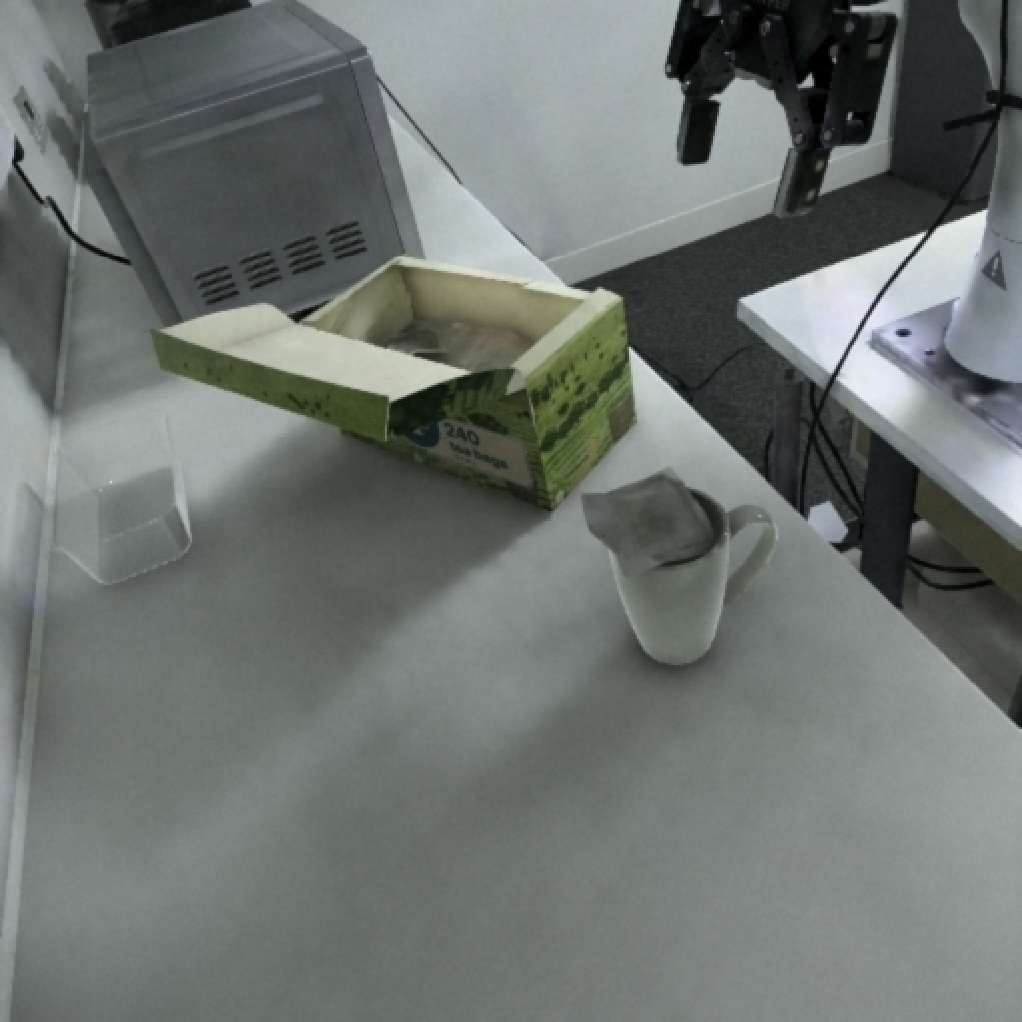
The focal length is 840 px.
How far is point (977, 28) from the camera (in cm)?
74.1
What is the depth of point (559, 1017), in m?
0.41
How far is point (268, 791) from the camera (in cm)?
53.0
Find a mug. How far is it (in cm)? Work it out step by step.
Position in the image: (661, 611)
Edges: (630, 622), (767, 511)
Size in the image = √((767 − 630)² + (622 − 511)²) = 176 px
True size ≈ 10.6 cm
Distance = focal length × true size / size in the image = 840 × 10.6 / 176 = 50.6 cm
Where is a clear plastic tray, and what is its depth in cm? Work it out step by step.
Position in the image: (134, 529)
Edges: (47, 514), (183, 484)
Size in the image = √((183 − 47)² + (514 − 484)²) = 139 px
True size ≈ 11.9 cm
Distance = focal length × true size / size in the image = 840 × 11.9 / 139 = 71.9 cm
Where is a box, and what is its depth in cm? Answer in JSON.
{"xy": [567, 396], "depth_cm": 63.1}
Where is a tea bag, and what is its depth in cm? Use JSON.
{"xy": [655, 504], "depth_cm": 49.0}
